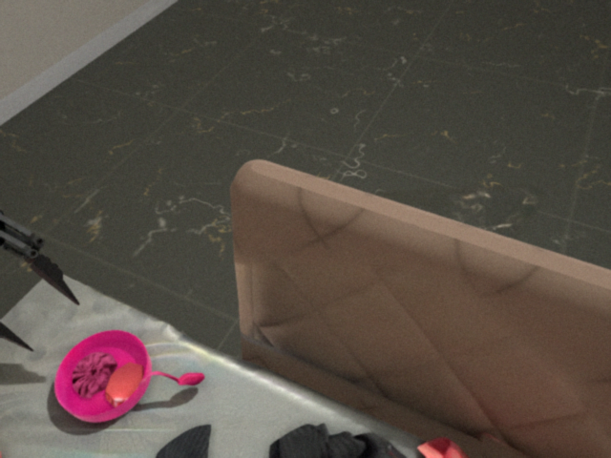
Q1. So how far is pixel [364, 357] from the magenta container @ [132, 347] in cm? A rough figure will do. Tell me briefly.
A1. distance from pixel [364, 357] to the magenta container @ [132, 347] is roughly 26 cm

Q2. Would pixel [604, 349] be farther from the viewpoint than pixel [366, 357]?
A2. No.

Q3. By what amount is pixel [308, 360] deeper than pixel [496, 281] in cm? A rough figure will do. Tell me briefly.
A3. From the viewpoint, pixel [308, 360] is farther than pixel [496, 281] by approximately 18 cm.

